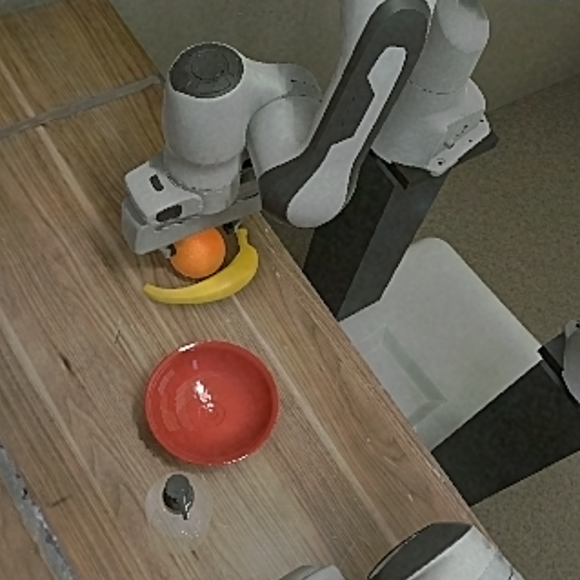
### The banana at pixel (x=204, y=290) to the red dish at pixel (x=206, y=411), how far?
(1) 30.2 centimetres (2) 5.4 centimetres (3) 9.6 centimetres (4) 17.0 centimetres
(4)

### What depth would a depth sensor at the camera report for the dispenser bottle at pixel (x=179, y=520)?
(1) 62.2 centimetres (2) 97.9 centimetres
(1)

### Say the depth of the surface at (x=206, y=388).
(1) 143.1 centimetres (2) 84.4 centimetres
(2)

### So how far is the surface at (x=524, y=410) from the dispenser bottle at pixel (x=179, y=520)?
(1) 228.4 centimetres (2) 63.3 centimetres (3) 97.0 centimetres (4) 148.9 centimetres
(2)

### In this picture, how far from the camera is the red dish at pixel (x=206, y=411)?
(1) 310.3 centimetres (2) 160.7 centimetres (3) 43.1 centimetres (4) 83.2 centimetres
(4)

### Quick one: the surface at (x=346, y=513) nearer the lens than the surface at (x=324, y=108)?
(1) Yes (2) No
(2)

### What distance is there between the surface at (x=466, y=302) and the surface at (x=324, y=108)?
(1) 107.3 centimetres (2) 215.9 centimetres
(1)

